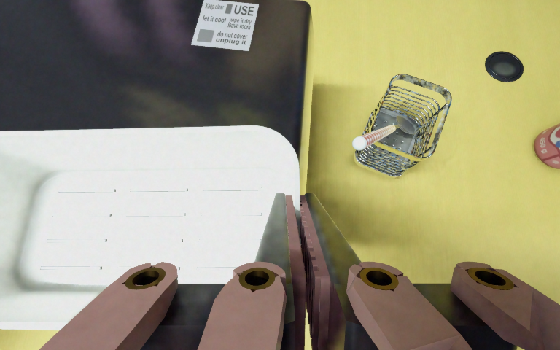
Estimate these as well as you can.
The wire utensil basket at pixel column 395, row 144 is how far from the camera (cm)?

38.7 centimetres

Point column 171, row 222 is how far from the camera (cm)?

14.0 centimetres

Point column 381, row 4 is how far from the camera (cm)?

47.1 centimetres

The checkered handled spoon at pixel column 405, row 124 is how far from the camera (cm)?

38.5 centimetres

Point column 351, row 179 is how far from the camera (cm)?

38.8 centimetres

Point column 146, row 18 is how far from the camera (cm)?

22.7 centimetres

